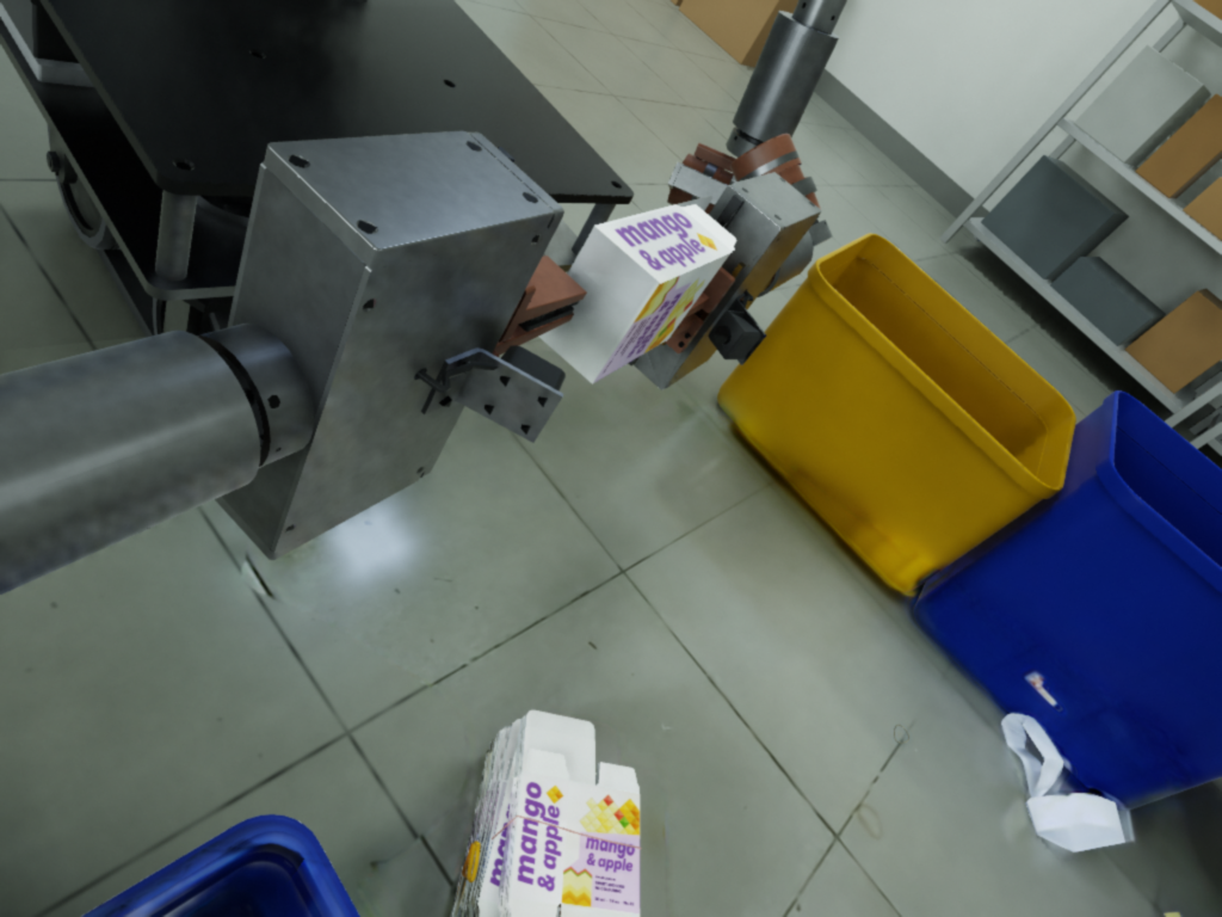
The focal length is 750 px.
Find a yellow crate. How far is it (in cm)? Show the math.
Location: (977, 439)
Edges: (791, 297), (1008, 524)
Apparent size = √((1008 − 791)² + (524 − 297)²) = 314 px
Actual size ≈ 46.9 cm
Depth = focal length × actual size ÷ apparent size = 750 × 46.9 ÷ 314 = 112.0 cm
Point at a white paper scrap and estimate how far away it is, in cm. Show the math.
Location: (1057, 822)
Edges: (1034, 827), (1118, 815)
Apparent size = √((1118 − 1034)² + (827 − 815)²) = 85 px
Actual size ≈ 11.2 cm
Depth = focal length × actual size ÷ apparent size = 750 × 11.2 ÷ 85 = 98.8 cm
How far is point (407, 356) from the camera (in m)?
0.239
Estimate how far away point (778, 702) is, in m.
0.964
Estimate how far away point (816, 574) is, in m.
1.173
